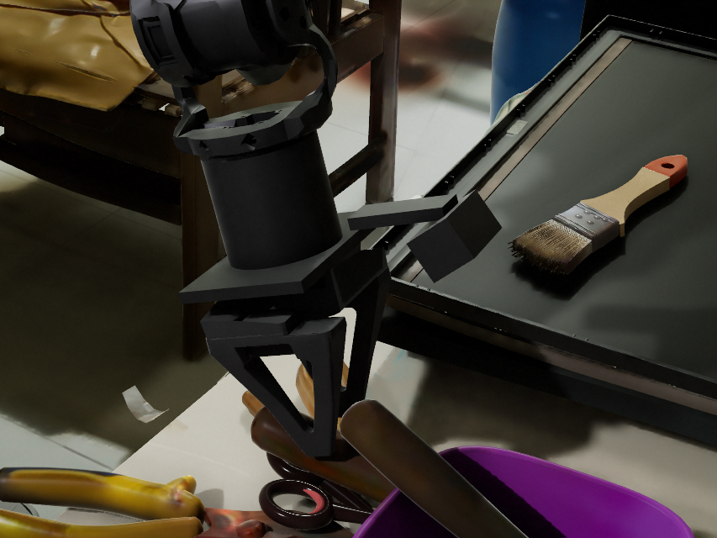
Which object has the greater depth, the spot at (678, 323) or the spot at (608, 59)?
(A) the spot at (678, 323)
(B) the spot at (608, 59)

(B)

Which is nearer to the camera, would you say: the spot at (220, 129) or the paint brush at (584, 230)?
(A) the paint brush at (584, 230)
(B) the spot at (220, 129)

(B)

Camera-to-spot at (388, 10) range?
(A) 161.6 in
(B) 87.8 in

(B)

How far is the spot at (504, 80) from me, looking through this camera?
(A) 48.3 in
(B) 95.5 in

(B)

